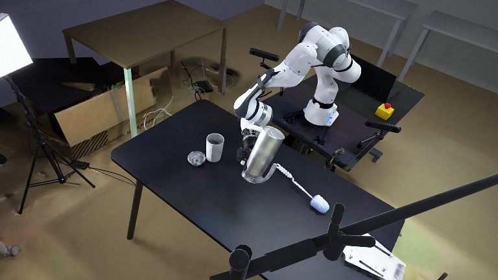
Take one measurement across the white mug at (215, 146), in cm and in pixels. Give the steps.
Physical size ≈ 14.0 cm
Endpoints: (215, 133), (215, 161)
Size in the image = 161 - 133 = 28 px
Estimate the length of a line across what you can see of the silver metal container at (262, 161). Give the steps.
Physical size ≈ 24.5 cm
Endpoints: (252, 183), (277, 129)
Size in the image = sqrt((277 - 252)^2 + (183 - 129)^2) = 60 px
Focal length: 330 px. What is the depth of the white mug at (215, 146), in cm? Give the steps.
Depth = focal length * physical size / size in the image = 330 * 14.0 / 28 = 165.0 cm
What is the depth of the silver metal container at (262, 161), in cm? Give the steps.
Depth = focal length * physical size / size in the image = 330 * 24.5 / 60 = 134.8 cm
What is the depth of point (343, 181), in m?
1.651
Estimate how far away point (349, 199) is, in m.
1.566
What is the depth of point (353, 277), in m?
1.272
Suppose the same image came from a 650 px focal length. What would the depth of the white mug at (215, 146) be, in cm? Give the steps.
Depth = focal length * physical size / size in the image = 650 * 14.0 / 28 = 325.0 cm
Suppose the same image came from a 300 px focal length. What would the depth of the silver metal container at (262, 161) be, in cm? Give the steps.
Depth = focal length * physical size / size in the image = 300 * 24.5 / 60 = 122.5 cm
